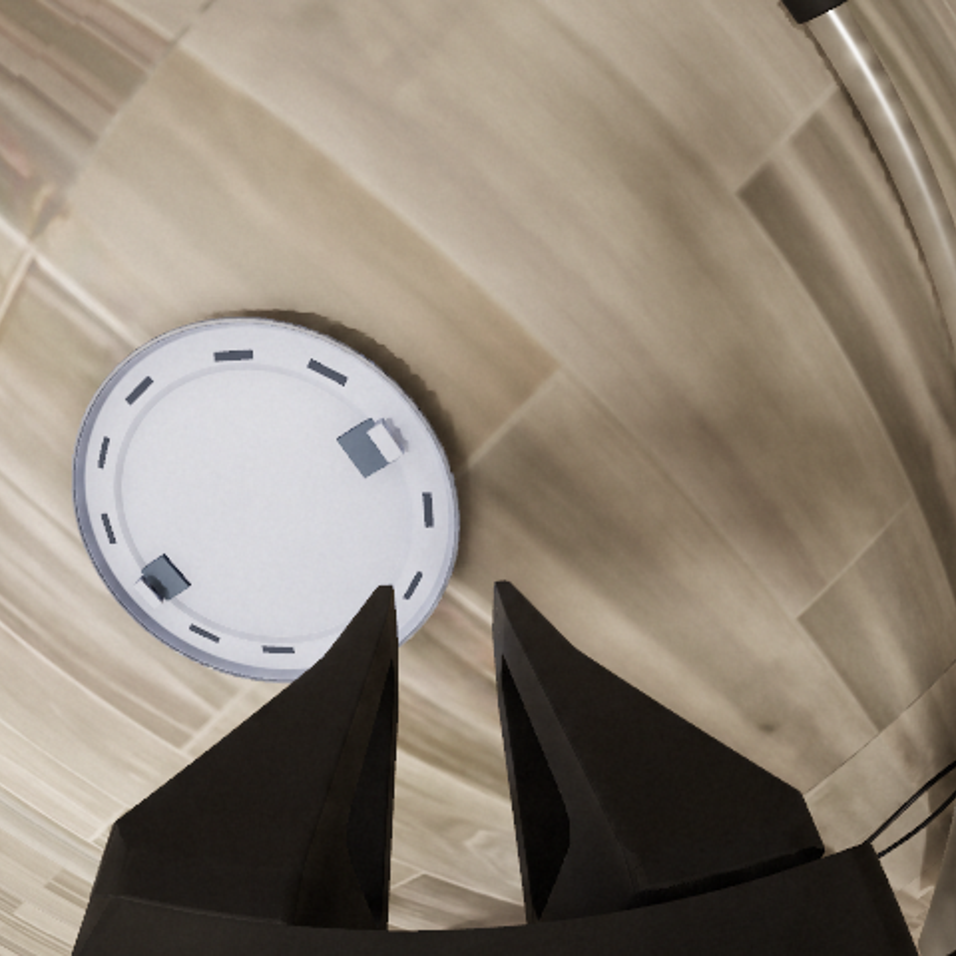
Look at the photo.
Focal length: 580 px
(1) how much to nudge the hand left or right for the round plastic cap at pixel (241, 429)
No need to be exact.
Solution: Left 2 inches.
(2) Which way is the spot at pixel (656, 82), left or right of the gripper jaws?
Solution: Right.
(3) Figure out the three-component gripper-frame offset to the spot at pixel (186, 148). No need to be exact.
Solution: Left 2 inches, then up 4 inches, then forward 2 inches.
(4) To center the spot at pixel (419, 70) on the gripper's axis, what sideways and vertical motion is required? No need to be exact.
Solution: Left 0 inches, then up 4 inches.
(5) What's the camera depth reading for the round plastic cap? No need to be exact.
Solution: 6 inches.
